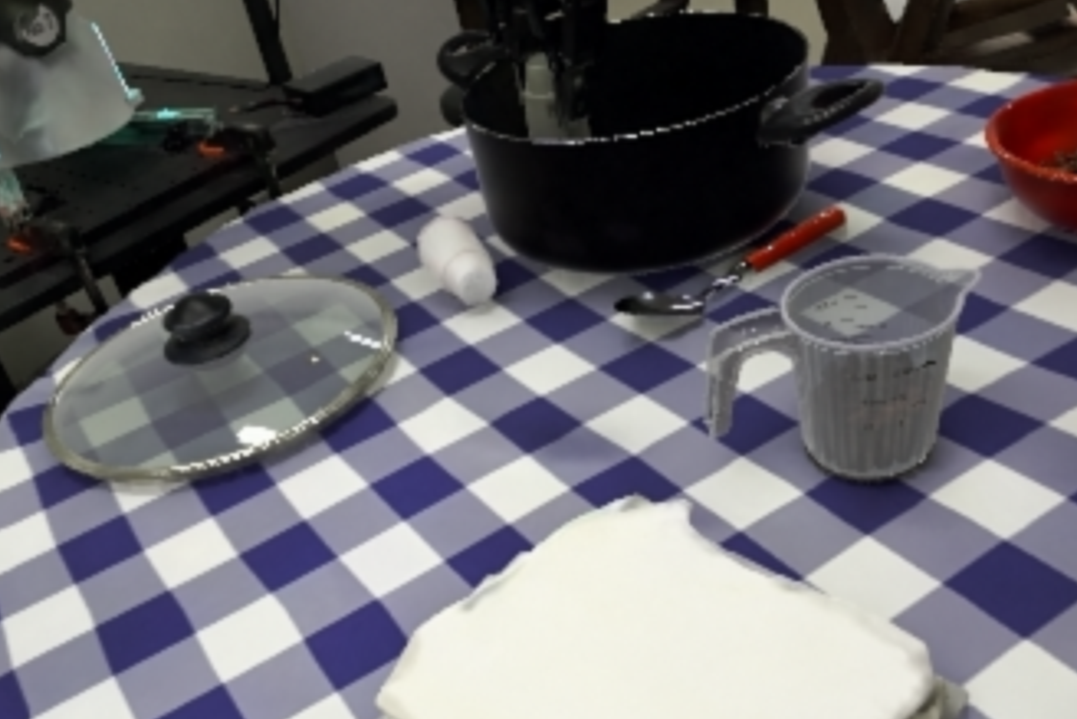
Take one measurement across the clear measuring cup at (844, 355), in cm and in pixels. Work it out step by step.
Real size ≈ 10.8 cm
Opposite edges: (722, 321), (945, 384)
Size in the image = √((945 − 722)² + (384 − 321)²) = 232 px
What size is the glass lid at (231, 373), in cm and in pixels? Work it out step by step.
Real size ≈ 23.8 cm
Opposite edges: (59, 460), (383, 298)
Size in the image = √((383 − 59)² + (460 − 298)²) = 362 px
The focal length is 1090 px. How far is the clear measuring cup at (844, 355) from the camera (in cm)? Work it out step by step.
Depth = focal length × real size ÷ size in the image = 1090 × 10.8 ÷ 232 = 50.7 cm
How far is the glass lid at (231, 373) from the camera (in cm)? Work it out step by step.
Depth = focal length × real size ÷ size in the image = 1090 × 23.8 ÷ 362 = 71.7 cm
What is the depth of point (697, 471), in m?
0.57
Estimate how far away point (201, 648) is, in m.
0.54
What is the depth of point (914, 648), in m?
0.41
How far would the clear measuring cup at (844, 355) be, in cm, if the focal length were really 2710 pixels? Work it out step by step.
Depth = focal length × real size ÷ size in the image = 2710 × 10.8 ÷ 232 = 126.2 cm
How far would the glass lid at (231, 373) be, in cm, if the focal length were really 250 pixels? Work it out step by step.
Depth = focal length × real size ÷ size in the image = 250 × 23.8 ÷ 362 = 16.4 cm
